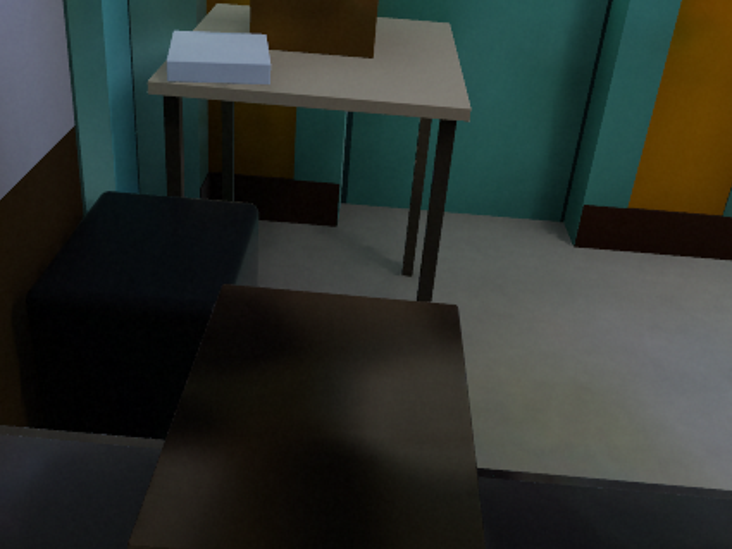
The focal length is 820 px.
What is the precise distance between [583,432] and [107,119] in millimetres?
1217

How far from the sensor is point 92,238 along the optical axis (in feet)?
4.303

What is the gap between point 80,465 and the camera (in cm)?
66.5

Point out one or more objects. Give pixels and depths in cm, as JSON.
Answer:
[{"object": "table", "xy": [438, 195], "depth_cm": 163.1}]

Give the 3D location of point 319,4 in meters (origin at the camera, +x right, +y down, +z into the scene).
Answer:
(-0.097, -0.563, 1.694)

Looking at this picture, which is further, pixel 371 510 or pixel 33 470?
pixel 33 470

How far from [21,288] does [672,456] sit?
1.383 m

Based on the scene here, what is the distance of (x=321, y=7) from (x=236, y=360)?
1311 millimetres

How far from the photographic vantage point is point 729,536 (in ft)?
2.160

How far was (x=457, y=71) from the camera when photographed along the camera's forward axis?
1716mm

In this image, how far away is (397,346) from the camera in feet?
1.858

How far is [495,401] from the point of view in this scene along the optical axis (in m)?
1.934

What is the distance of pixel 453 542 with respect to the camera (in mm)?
422

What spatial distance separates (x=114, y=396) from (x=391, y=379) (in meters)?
0.826

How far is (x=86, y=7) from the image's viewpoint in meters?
1.366

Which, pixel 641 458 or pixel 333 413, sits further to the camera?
pixel 641 458

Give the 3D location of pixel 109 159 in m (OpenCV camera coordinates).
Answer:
(-0.492, -0.221, 1.562)

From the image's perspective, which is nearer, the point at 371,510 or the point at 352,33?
the point at 371,510
